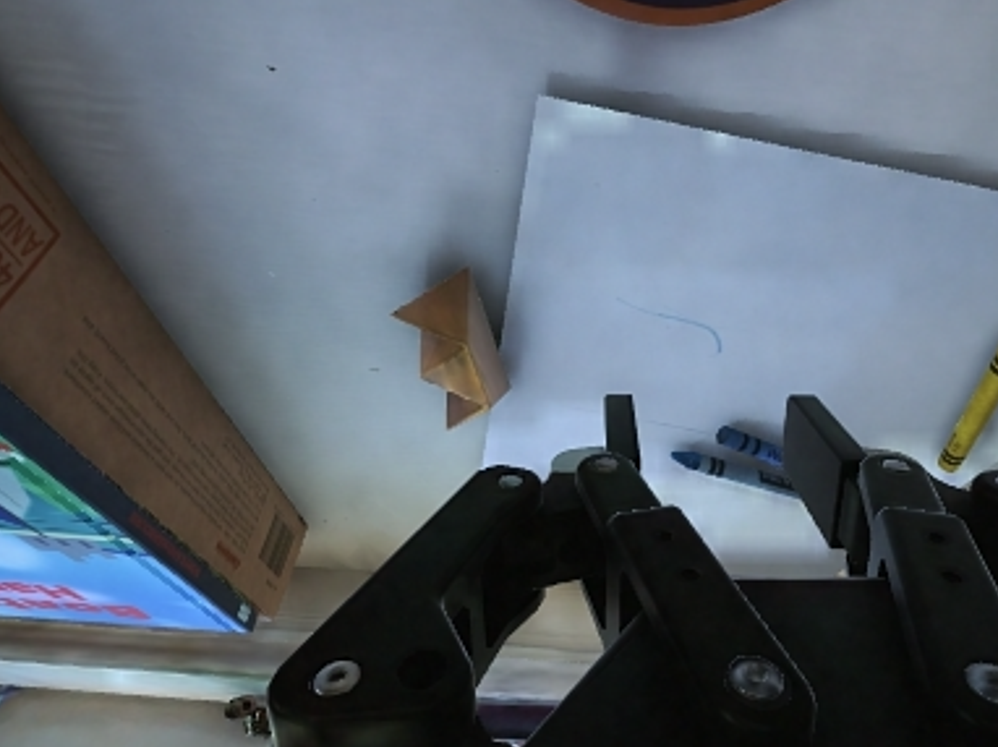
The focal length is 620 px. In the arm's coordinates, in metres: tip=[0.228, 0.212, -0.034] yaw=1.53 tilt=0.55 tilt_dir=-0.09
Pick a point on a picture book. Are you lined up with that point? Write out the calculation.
Picture book: pixel (37, 552)
Where the gripper would land: (693, 300)
Error right in the picture ≈ -0.239 m
Error up in the picture ≈ -0.083 m
Picture right, in the arm's axes = (cos(yaw), sin(yaw)) = (cos(1.53), sin(1.53)) = (0.041, 0.999)
Picture up, in the arm's axes = (-sin(yaw), cos(yaw)) = (-0.999, 0.041)
Move = error right · picture right + error up · picture up = -0.239 · (0.041, 0.999) + (-0.083) · (-0.999, 0.041) = (0.073, -0.242) m
Target = tip + move = (0.228, 0.212) + (0.073, -0.242) = (0.301, -0.030) m
Distance to move = √(0.073² + (-0.242)²) = 0.253 m
Lined up (within 0.02 m)? 0.253 ≥ 0.02, so no
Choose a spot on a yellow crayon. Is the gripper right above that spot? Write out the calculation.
Yellow crayon: pixel (991, 380)
Where the gripper would land: (693, 300)
Error right in the picture ≈ 0.105 m
Error up in the picture ≈ -0.031 m
Picture right, in the arm's axes = (cos(yaw), sin(yaw)) = (cos(1.53), sin(1.53)) = (0.041, 0.999)
Picture up, in the arm's axes = (-sin(yaw), cos(yaw)) = (-0.999, 0.041)
Move = error right · picture right + error up · picture up = 0.105 · (0.041, 0.999) + (-0.031) · (-0.999, 0.041) = (0.035, 0.104) m
Target = tip + move = (0.228, 0.212) + (0.035, 0.104) = (0.263, 0.316) m
Distance to move = √(0.035² + 0.104²) = 0.110 m
Lined up (within 0.02 m)? 0.110 ≥ 0.02, so no
